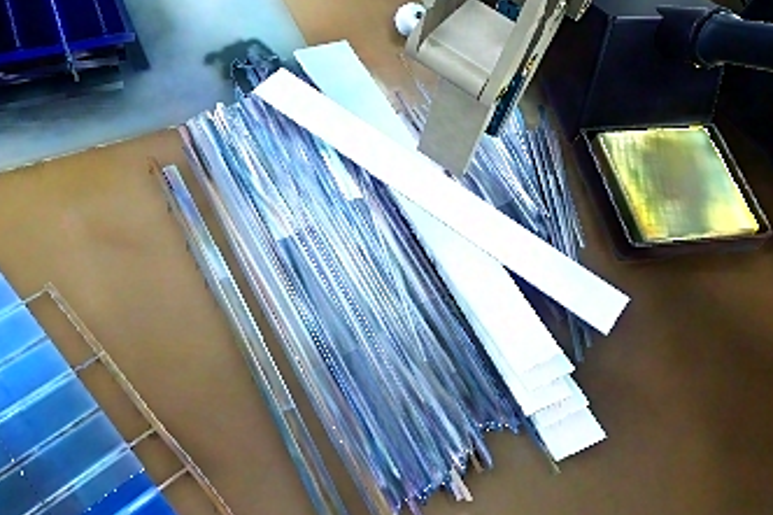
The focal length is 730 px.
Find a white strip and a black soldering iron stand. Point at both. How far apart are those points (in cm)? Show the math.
White strip: pixel (552, 276), depth ≈ 30.1 cm
Black soldering iron stand: pixel (625, 61), depth ≈ 33.2 cm
Offset across the image ≈ 10.7 cm
Depth offset = 33.2 - 30.1 = 3.1 cm
Distance = √(offset across the image² + depth offset²) = √(10.7² + 3.1²) = 11.1 cm
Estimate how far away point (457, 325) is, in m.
0.297
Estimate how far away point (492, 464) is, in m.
0.273
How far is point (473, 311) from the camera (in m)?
0.292
